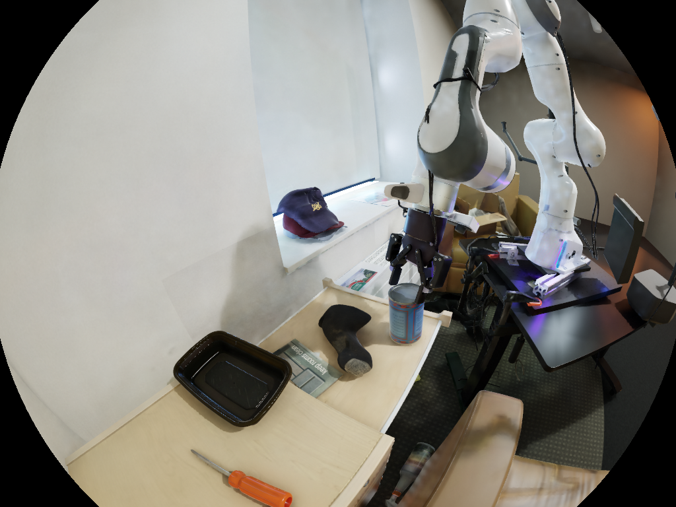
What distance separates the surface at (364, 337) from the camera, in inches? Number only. 20.4
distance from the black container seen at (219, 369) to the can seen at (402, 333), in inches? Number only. 14.9
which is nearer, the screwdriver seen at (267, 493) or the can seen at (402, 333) screwdriver
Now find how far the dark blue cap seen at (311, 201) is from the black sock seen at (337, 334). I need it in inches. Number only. 21.4
